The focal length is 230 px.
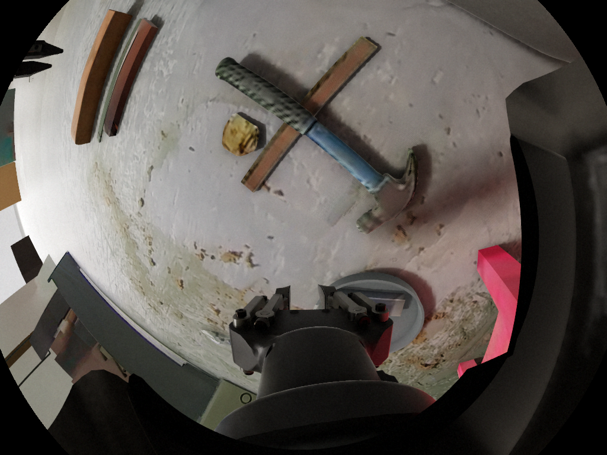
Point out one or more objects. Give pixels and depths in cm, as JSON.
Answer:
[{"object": "long brown wooden block", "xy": [96, 79], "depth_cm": 24.6}, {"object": "brown thin wood strip", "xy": [350, 61], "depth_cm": 19.6}, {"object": "yellow scrap", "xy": [242, 134], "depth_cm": 25.6}, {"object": "reddish-brown batten", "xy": [117, 104], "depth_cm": 26.8}]

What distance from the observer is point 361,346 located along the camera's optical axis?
81 mm

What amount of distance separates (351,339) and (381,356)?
0.136ft

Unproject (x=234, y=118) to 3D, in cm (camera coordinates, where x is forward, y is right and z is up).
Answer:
(25.2, -8.7, 13.8)

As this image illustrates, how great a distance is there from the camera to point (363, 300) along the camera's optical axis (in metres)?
0.133

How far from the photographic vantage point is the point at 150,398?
10mm

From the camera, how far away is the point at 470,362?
1.049 feet

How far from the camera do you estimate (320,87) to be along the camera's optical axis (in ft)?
0.707

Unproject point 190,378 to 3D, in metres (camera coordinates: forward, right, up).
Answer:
(0.578, -0.384, -0.513)

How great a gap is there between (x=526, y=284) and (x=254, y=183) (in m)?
0.288

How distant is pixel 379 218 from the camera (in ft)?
0.797

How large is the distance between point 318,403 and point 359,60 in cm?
27.4

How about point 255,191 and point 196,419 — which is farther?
point 196,419

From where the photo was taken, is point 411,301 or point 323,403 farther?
point 411,301

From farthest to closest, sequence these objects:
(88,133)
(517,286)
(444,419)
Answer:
(88,133) → (517,286) → (444,419)

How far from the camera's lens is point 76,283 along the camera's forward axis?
588mm

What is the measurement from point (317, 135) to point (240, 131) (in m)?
0.101

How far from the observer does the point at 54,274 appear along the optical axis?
1.828 ft
